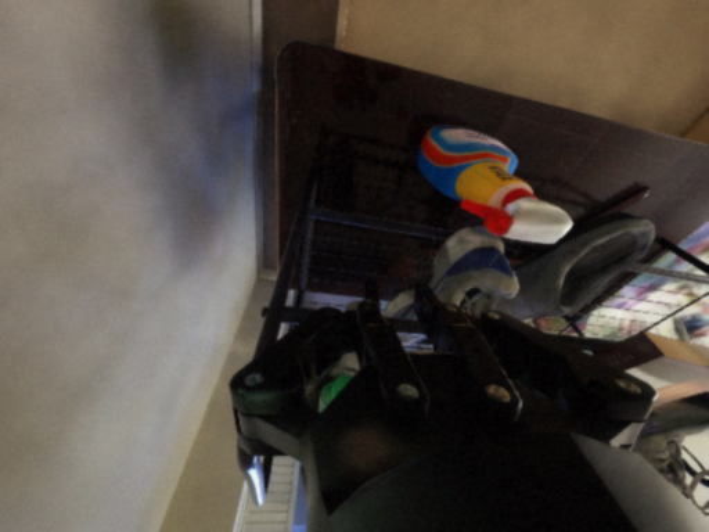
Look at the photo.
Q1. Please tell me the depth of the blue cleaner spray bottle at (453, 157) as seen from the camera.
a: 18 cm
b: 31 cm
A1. b

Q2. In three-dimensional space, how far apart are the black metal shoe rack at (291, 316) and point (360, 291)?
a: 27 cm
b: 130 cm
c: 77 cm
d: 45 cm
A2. d

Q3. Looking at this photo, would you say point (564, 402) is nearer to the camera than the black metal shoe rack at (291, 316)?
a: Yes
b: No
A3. a

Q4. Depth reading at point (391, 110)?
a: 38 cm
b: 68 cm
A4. a

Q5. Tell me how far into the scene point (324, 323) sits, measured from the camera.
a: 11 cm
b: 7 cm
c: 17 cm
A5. a

